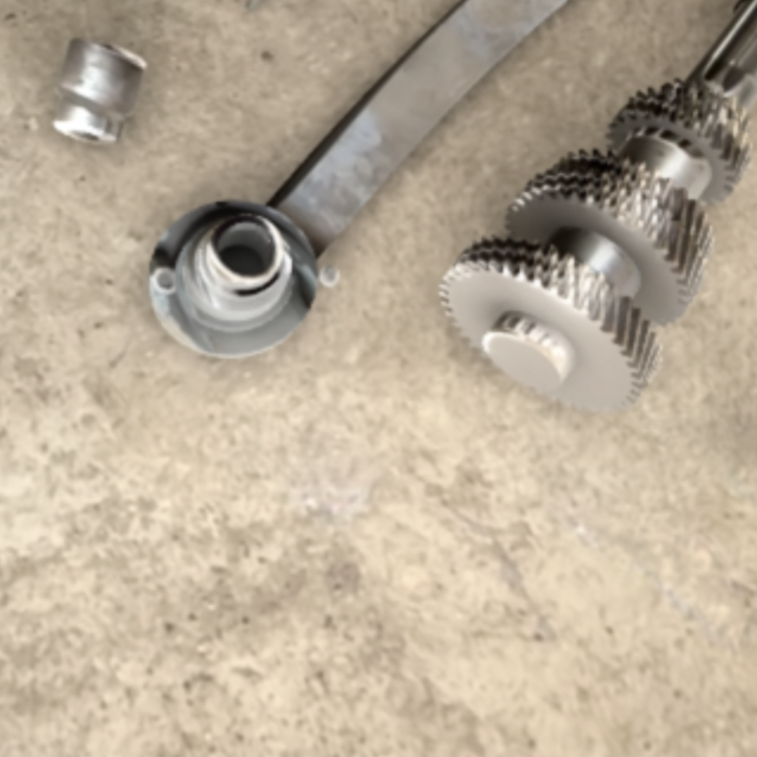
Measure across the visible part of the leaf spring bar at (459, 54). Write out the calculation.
Real size: about 6.2 cm
Edge pixels: (432, 26), (483, 78)
Apparent size = sqrt((483 - 432)^2 + (78 - 26)^2) = 73 px
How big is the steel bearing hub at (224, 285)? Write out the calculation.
Real size: about 13.1 cm
Edge pixels: (174, 336), (290, 220)
Apparent size = sqrt((290 - 174)^2 + (336 - 220)^2) = 164 px
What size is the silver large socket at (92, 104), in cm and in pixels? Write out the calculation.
Real size: about 8.2 cm
Edge pixels: (83, 142), (109, 45)
Apparent size = sqrt((109 - 83)^2 + (142 - 45)^2) = 100 px
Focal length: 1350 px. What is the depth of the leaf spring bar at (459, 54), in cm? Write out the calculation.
Distance = focal length * real size / apparent size = 1350 * 6.2 / 73 = 114.7 cm
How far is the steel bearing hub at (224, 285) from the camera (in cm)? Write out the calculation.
Distance = focal length * real size / apparent size = 1350 * 13.1 / 164 = 107.8 cm
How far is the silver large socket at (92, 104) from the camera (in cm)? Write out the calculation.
Distance = focal length * real size / apparent size = 1350 * 8.2 / 100 = 110.7 cm
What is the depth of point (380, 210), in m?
1.133
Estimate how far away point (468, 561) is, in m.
1.091
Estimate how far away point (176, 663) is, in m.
1.050
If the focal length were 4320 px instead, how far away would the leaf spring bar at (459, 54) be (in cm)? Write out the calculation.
Distance = focal length * real size / apparent size = 4320 * 6.2 / 73 = 366.9 cm
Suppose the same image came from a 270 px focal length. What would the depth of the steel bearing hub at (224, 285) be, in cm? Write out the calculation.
Distance = focal length * real size / apparent size = 270 * 13.1 / 164 = 21.6 cm
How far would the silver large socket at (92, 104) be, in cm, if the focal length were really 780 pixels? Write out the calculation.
Distance = focal length * real size / apparent size = 780 * 8.2 / 100 = 64.0 cm
